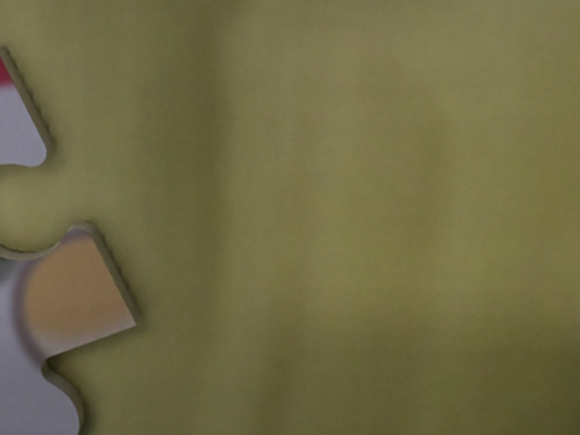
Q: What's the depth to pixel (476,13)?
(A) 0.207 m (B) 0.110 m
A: B
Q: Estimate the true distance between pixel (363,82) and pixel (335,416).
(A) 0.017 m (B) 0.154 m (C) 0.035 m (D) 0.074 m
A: C
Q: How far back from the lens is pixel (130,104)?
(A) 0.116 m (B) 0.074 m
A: A
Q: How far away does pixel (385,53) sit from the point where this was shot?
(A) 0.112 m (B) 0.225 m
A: A
